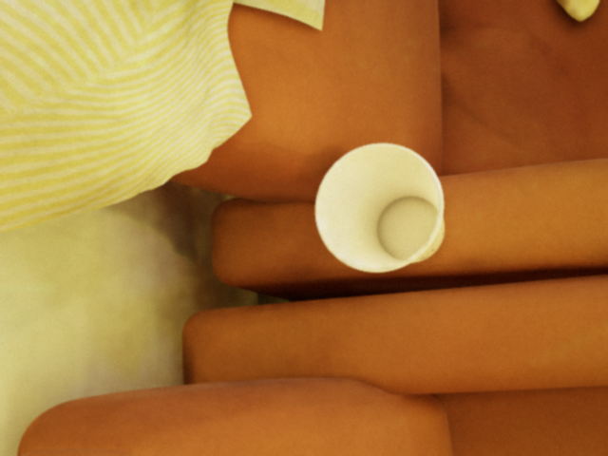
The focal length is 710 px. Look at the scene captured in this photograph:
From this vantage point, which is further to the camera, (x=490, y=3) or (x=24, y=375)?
(x=490, y=3)

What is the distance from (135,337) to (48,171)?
258 mm

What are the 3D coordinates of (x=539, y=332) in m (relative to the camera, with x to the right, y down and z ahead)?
(0.177, 0.079, 0.535)

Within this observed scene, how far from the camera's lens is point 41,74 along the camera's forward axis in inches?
13.97

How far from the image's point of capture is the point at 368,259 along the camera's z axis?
51.7 centimetres

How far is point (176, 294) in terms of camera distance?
72.7cm

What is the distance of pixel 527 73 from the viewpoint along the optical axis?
2.490ft

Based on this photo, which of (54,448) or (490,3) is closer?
(54,448)

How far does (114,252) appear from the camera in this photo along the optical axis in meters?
0.589

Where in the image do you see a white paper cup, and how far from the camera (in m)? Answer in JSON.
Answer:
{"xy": [404, 210], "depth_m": 0.583}

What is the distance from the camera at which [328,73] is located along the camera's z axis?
0.513m

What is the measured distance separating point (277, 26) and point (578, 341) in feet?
1.034

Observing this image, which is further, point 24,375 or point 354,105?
point 354,105

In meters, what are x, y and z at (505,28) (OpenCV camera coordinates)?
(0.219, -0.217, 0.771)

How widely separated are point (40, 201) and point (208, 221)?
1.552ft

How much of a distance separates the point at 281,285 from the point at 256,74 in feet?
0.841

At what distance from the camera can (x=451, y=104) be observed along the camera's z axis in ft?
2.541

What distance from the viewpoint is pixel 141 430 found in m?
0.395
